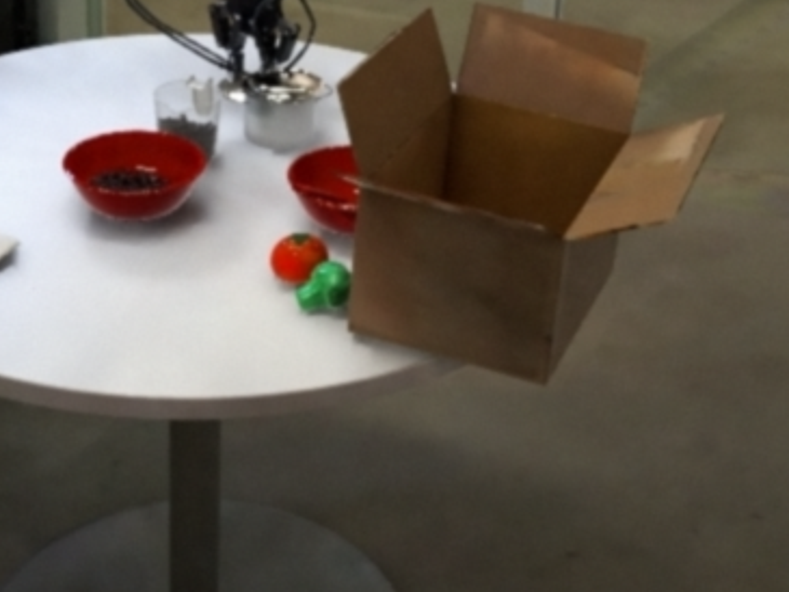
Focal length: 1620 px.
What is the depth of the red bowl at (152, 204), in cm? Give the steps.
True size ≈ 14.6 cm
Edges: (67, 176), (198, 176)
Size in the image = 198 − 67 = 131 px
Distance from the camera = focal length × true size ÷ size in the image = 1620 × 14.6 ÷ 131 = 180.5 cm
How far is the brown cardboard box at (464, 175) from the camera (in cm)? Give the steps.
True size ≈ 29.7 cm
Edges: (350, 144), (647, 226)
Size in the image = √((647 − 350)² + (226 − 144)²) = 308 px
Distance from the camera = focal length × true size ÷ size in the image = 1620 × 29.7 ÷ 308 = 156.2 cm
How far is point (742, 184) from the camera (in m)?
3.622
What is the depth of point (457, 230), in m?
1.540
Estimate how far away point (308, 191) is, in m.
1.786
